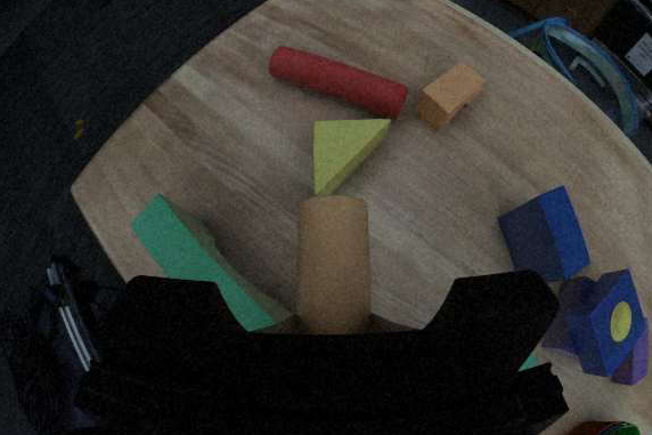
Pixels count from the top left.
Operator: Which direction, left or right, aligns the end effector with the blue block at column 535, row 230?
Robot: Confirmed: right.
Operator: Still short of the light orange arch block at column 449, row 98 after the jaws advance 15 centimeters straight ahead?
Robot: yes
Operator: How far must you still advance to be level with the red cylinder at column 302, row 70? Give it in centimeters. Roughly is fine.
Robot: Approx. 23 centimeters.
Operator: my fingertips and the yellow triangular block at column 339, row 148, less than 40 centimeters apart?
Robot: yes
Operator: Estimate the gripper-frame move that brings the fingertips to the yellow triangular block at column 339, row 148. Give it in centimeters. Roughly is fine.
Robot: Move 1 centimeter right, 4 centimeters up and 15 centimeters forward.
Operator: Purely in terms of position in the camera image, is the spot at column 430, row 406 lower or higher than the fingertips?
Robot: The spot at column 430, row 406 is lower in the camera image.
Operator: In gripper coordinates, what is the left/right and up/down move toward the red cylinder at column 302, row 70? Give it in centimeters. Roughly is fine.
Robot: You'd move 3 centimeters left and 11 centimeters up.
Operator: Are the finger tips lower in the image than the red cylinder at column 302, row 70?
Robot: Yes.
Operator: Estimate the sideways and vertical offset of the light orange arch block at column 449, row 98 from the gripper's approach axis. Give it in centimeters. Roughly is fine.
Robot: The in-plane displacement from the gripper axis to the light orange arch block at column 449, row 98 amounts to 12 centimeters right and 9 centimeters up.
